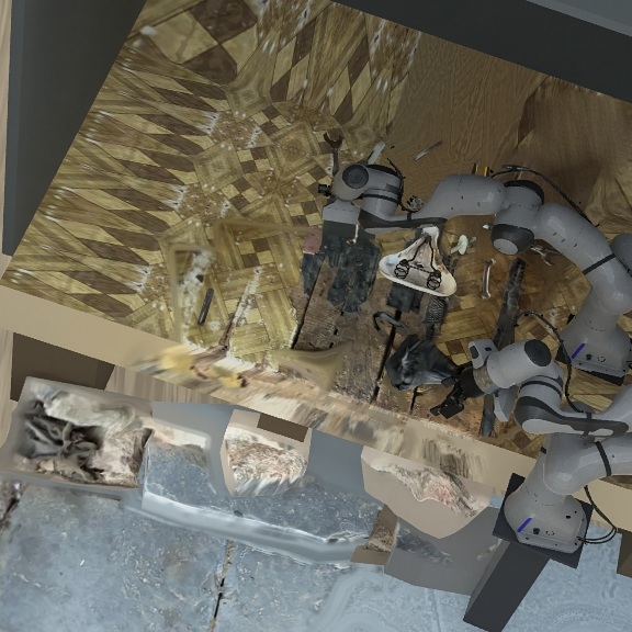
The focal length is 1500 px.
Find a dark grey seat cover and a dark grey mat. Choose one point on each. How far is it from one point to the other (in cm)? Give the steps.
Dark grey seat cover: at (406, 371), depth ≈ 410.8 cm
Dark grey mat: at (362, 246), depth ≈ 434.6 cm
Difference in the image plane ≈ 37.7 cm
Depth difference = 434.6 - 410.8 = 23.8 cm
Total distance = sqrt(difference in the image plane^2 + depth difference^2) = sqrt(37.7^2 + 23.8^2) = 44.6 cm
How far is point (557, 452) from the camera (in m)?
3.604
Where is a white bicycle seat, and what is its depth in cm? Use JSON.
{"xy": [435, 268], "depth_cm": 434.7}
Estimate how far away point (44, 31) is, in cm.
357.2
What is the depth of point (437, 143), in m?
4.652
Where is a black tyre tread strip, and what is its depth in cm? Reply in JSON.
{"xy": [436, 316], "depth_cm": 425.6}
